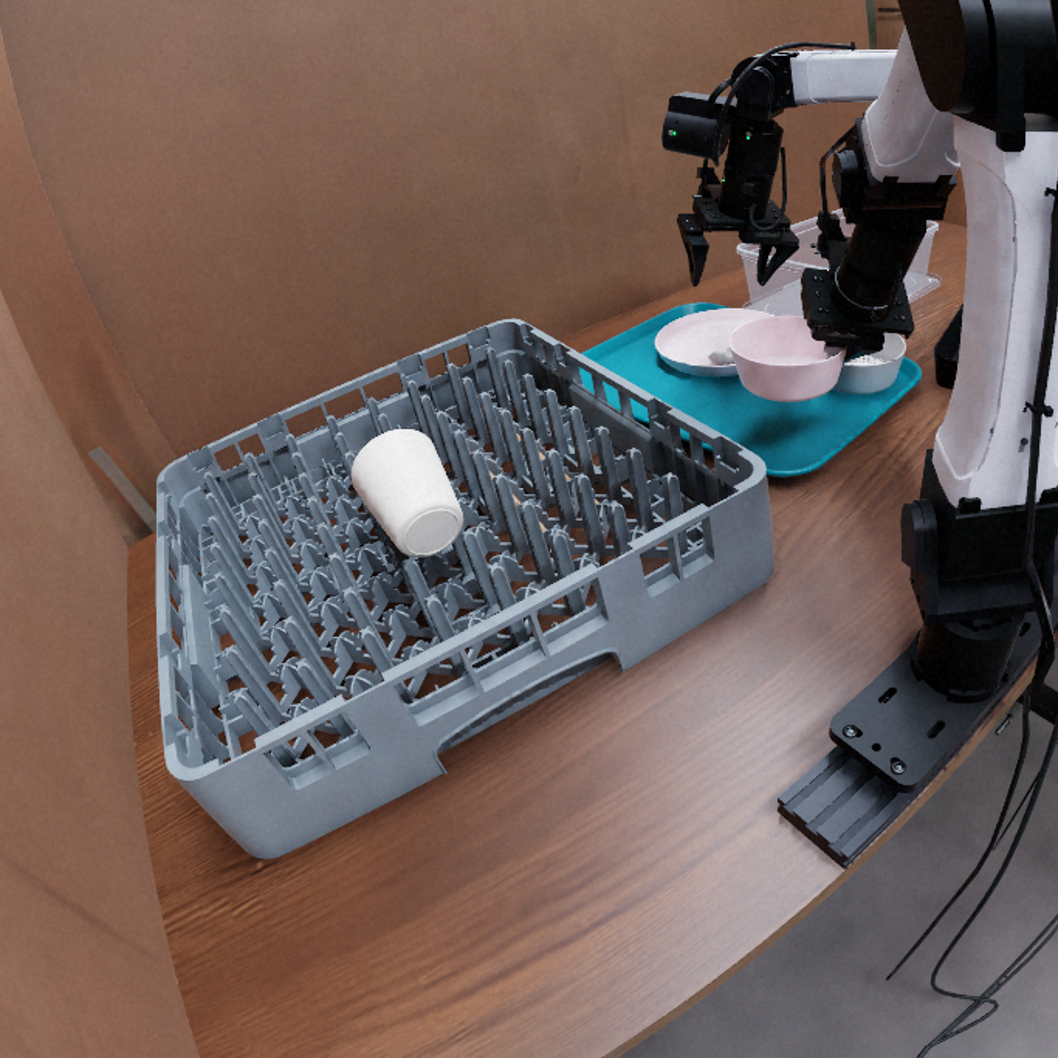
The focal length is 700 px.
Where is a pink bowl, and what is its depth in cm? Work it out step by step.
Pixel: (795, 367)
Edge pixels: (732, 358), (843, 358)
Apparent size = 843 - 732 = 111 px
Actual size ~ 10.7 cm
Distance from the camera = focal length * actual size / apparent size = 700 * 10.7 / 111 = 67.5 cm
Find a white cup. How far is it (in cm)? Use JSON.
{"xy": [420, 496], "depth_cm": 49.9}
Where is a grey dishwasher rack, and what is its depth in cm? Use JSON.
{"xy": [739, 530], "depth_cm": 53.0}
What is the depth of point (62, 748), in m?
0.35
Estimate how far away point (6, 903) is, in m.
0.20
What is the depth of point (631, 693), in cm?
49.9
